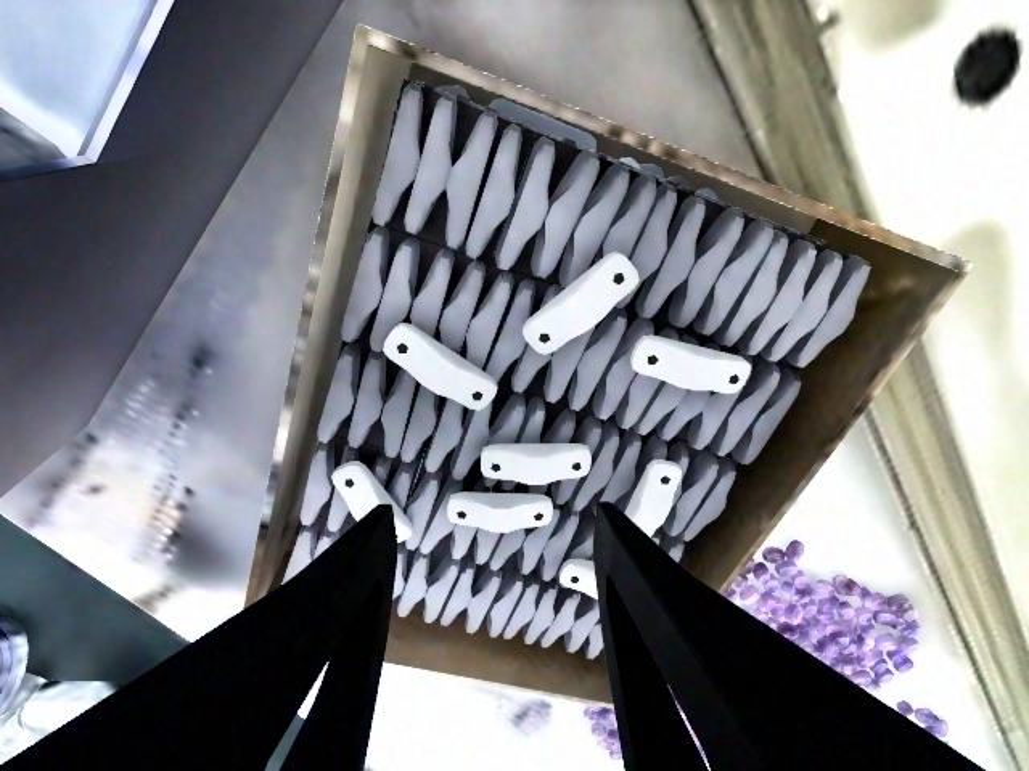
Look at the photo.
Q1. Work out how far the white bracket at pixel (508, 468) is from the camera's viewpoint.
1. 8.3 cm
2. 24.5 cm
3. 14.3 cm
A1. 3

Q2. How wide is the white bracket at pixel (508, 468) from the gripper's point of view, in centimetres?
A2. 1.1 cm

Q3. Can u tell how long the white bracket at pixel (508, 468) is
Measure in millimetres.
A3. 29 mm

